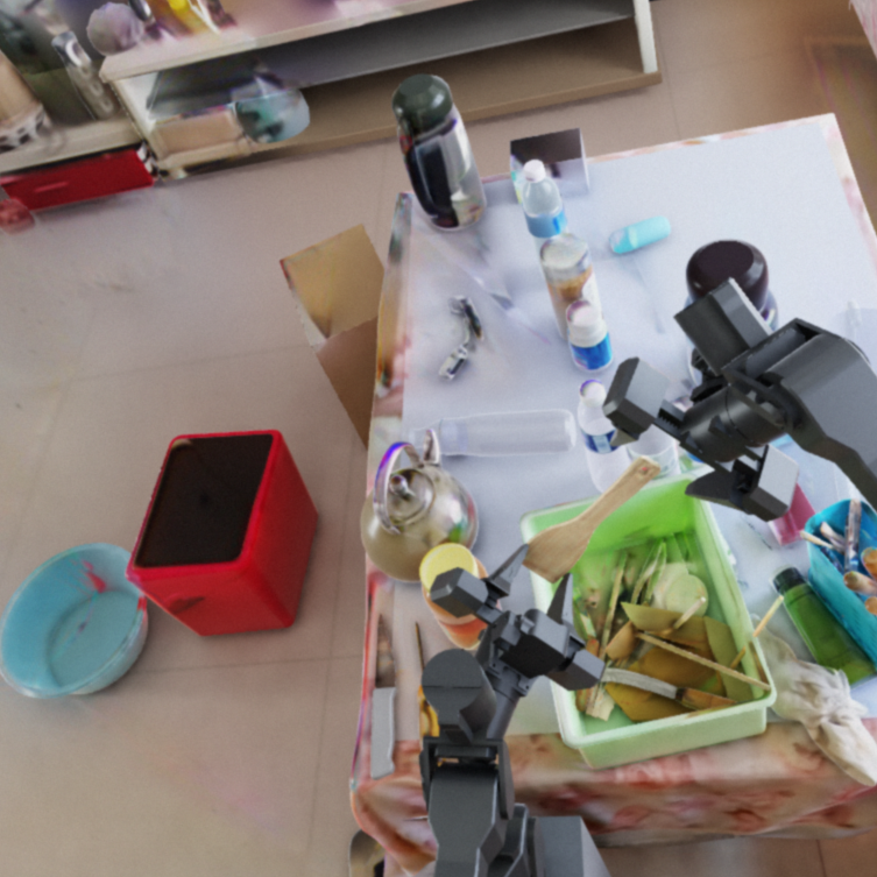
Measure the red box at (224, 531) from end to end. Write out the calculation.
Real span ≈ 41.1 cm
Edge pixels: (201, 635), (247, 431)
Apparent span = √((247 − 201)² + (635 − 431)²) = 209 px
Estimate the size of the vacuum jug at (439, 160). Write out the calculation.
Real span ≈ 30.2 cm
Edge pixels: (411, 76), (462, 229)
Apparent span = √((462 − 411)² + (229 − 76)²) = 161 px
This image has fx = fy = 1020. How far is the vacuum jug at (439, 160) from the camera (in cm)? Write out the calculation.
Distance from the camera = focal length × real span / apparent span = 1020 × 30.2 / 161 = 191.3 cm
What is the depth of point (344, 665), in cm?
189.1
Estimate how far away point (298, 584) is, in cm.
200.0
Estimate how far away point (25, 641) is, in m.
2.054
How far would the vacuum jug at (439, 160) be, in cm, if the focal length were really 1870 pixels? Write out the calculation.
Distance from the camera = focal length × real span / apparent span = 1870 × 30.2 / 161 = 350.8 cm
